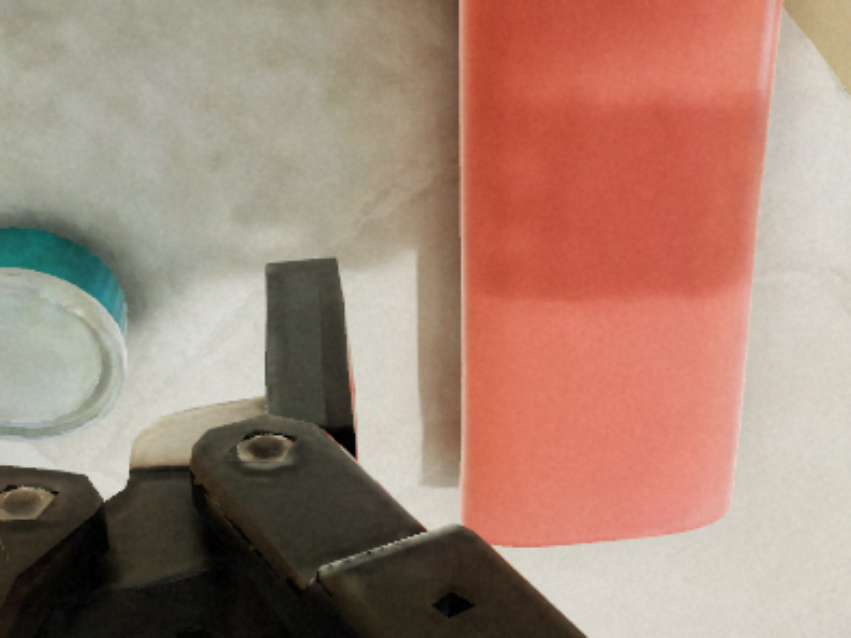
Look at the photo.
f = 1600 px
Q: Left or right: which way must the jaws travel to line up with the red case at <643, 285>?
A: right
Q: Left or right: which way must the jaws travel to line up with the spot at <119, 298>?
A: left
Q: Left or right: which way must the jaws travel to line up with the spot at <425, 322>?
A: left
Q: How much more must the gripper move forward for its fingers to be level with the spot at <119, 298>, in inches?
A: approx. 2 inches
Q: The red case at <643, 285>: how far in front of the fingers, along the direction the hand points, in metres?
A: approx. 0.03 metres
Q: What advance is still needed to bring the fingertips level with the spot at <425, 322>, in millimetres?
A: approx. 56 millimetres
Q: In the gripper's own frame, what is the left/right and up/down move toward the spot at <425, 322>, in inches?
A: 1 inch left / 1 inch down
